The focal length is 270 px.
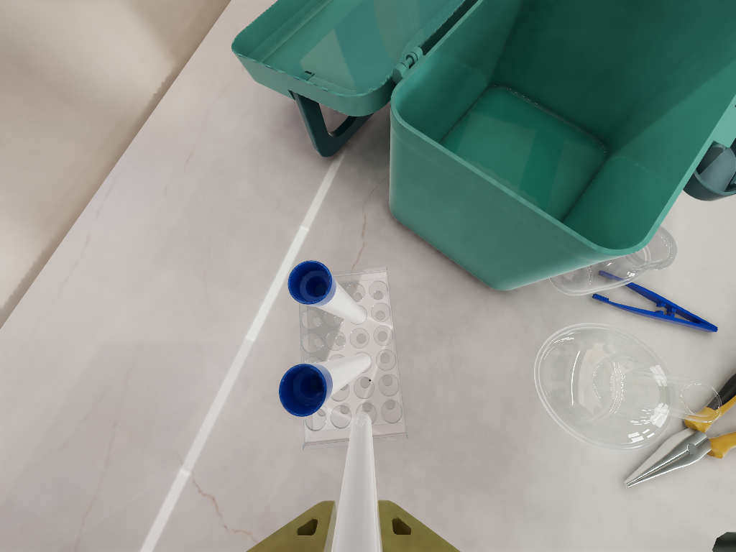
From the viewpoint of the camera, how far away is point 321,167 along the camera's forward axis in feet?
0.950

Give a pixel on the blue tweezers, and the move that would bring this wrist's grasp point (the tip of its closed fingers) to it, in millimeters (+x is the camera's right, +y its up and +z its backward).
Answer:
[689, 316], offset (283, 41, -146)

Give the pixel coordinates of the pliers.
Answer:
(691,446)

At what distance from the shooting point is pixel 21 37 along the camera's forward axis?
21.7 cm

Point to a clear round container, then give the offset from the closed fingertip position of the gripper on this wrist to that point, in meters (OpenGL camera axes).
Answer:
[604, 364], offset (0.165, 0.015, -0.096)

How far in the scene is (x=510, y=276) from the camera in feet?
0.679

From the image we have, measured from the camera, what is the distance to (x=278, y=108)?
1.016ft

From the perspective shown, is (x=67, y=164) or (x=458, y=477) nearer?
(x=458, y=477)

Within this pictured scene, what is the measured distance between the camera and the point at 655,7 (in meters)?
0.196

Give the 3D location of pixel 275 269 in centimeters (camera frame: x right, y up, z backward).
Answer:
(-9.0, 0.7, -26.4)

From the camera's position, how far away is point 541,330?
0.244 m

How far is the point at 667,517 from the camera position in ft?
0.682

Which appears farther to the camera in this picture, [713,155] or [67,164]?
[67,164]

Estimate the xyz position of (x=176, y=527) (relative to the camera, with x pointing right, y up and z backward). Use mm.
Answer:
(-152, -200, -215)

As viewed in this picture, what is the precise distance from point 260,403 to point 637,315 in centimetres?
34.3

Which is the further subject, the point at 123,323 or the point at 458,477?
the point at 123,323

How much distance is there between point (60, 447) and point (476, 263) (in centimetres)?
38.6

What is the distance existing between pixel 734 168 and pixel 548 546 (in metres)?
0.286

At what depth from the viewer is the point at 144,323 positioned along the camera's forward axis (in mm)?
255

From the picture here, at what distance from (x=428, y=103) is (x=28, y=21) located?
325mm
